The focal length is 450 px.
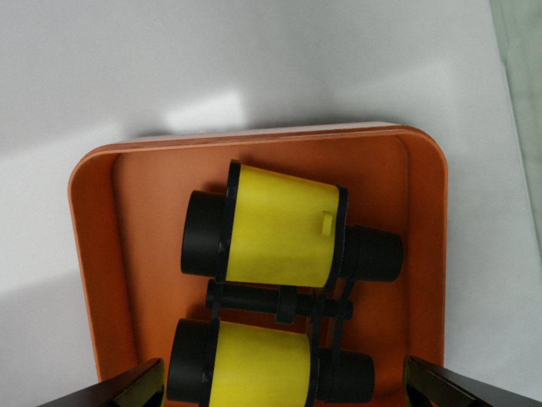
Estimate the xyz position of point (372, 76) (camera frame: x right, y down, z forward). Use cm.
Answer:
(5.8, -7.2, 25.5)

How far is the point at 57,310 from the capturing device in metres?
0.284

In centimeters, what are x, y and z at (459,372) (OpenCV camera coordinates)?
(12.4, 11.1, 29.5)

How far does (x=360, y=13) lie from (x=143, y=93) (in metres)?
0.130

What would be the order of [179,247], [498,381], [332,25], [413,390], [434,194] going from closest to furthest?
[413,390]
[434,194]
[332,25]
[179,247]
[498,381]

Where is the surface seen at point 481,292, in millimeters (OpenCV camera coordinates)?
(133, 56, 283)

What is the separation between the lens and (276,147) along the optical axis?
260 millimetres

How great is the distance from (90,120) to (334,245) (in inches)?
6.18

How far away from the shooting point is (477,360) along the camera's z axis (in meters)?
0.293

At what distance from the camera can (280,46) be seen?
0.826 feet

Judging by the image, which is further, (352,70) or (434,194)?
(352,70)

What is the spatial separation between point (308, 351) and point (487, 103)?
6.87 inches

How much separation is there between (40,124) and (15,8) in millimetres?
63

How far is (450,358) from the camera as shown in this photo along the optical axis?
29.3 cm

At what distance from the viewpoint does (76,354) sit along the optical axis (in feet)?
0.954

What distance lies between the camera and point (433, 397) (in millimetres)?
147

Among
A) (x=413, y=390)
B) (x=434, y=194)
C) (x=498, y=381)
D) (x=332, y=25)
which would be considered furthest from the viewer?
(x=498, y=381)

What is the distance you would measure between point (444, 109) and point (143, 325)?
0.738 feet

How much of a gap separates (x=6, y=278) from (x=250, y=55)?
8.02 inches

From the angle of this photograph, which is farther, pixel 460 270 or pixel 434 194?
pixel 460 270

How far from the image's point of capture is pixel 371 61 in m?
0.254

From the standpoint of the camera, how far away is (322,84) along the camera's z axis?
0.256 metres
